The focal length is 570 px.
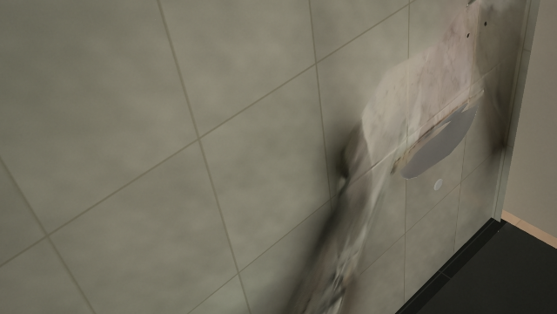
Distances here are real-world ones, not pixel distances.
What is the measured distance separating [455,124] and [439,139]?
8.0cm

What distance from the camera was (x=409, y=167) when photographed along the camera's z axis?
1.695 metres

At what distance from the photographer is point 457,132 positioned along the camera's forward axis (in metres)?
1.811

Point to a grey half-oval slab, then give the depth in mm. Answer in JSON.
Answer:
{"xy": [437, 146], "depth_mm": 1757}

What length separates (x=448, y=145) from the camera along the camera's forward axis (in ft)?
5.929

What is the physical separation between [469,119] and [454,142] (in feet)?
0.297

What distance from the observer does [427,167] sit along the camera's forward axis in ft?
5.831

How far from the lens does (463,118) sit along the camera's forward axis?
5.905 feet

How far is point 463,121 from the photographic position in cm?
181.1

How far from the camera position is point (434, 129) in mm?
1701

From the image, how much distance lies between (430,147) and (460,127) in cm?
16.0

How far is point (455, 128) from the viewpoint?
5.878ft

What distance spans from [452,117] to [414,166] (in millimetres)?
198

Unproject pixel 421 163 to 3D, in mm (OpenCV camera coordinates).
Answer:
(435, 20, 1736)

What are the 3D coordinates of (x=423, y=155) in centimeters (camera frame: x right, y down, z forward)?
(43.7, -0.4, 172.2)
